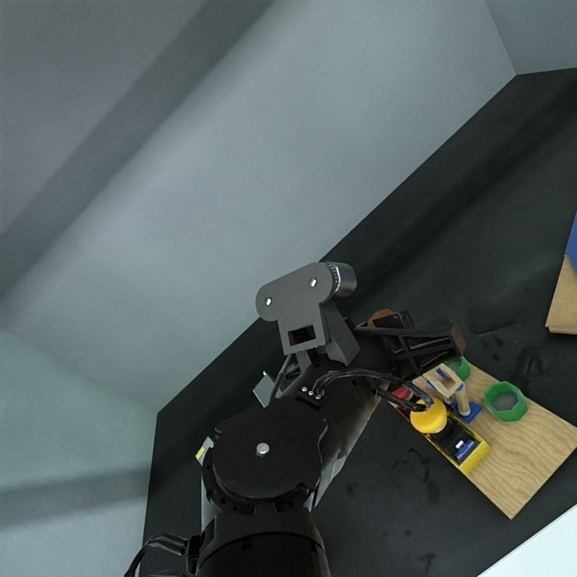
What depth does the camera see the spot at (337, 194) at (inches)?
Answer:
Maybe 37.2 inches.
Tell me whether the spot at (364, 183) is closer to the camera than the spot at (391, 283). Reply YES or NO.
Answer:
NO
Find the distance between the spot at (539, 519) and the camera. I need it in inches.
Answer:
About 14.5 inches.
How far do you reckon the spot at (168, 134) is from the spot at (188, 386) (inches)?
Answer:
Straight line: 26.8 inches.
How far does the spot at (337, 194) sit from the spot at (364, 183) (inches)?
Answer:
Roughly 3.1 inches in a straight line.
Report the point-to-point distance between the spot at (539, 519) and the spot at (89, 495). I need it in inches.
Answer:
They're about 31.2 inches apart.
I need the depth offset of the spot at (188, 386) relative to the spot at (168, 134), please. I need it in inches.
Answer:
by 10.7 inches
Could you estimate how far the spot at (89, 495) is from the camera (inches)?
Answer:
Looks like 29.7 inches.
